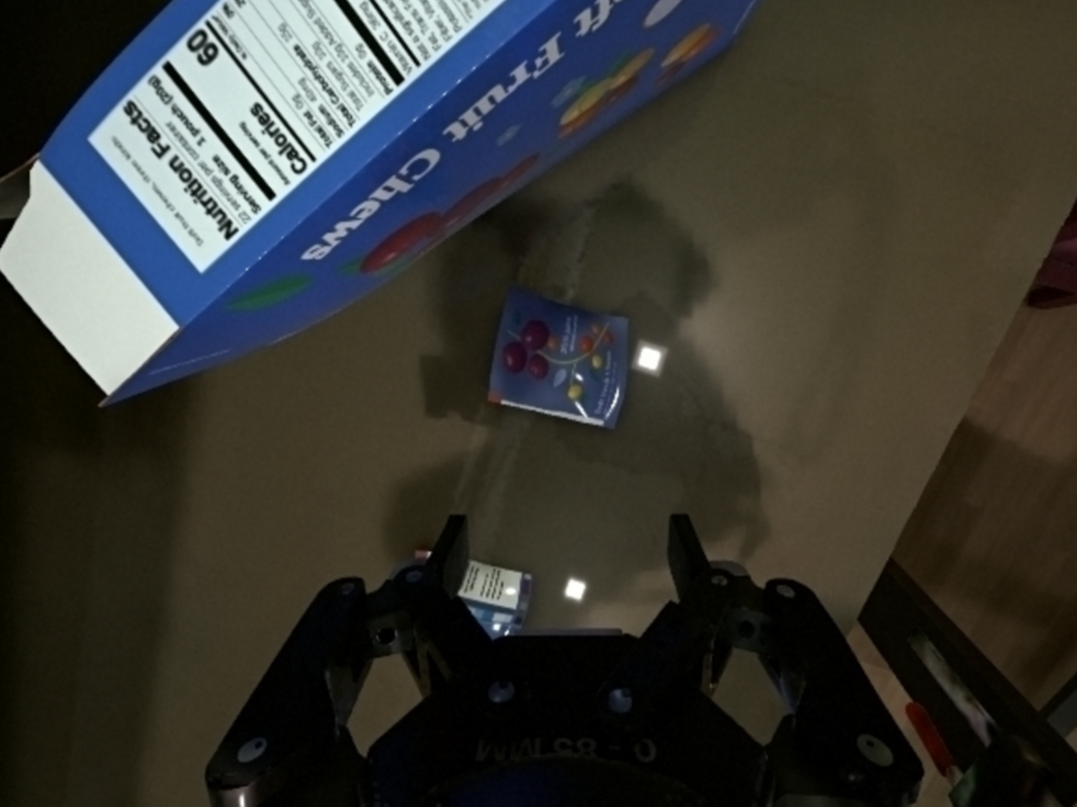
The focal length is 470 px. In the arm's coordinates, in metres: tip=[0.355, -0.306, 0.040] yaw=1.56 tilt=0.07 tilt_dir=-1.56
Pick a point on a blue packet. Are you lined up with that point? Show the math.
Blue packet: at (559, 349)
Going straight down, the gripper lands at: (580, 441)
Gap right in the picture: about -0.011 m
Gap up in the picture: about 0.061 m
Picture right, in the arm's axes = (cos(yaw), sin(yaw)) = (cos(1.56), sin(1.56)) = (0.011, 1.000)
Picture up, in the arm's axes = (-sin(yaw), cos(yaw)) = (-1.000, 0.011)
Move = gap right * picture right + gap up * picture up = -0.011 * (0.011, 1.000) + 0.061 * (-1.000, 0.011) = (-0.061, -0.010) m
New position = tip + move = (0.355, -0.306) + (-0.061, -0.010) = (0.294, -0.316) m
Distance to move = sqrt((-0.061)^2 + (-0.010)^2) = 0.062 m
Lined up (within 0.02 m)? 0.062 >= 0.02, so no
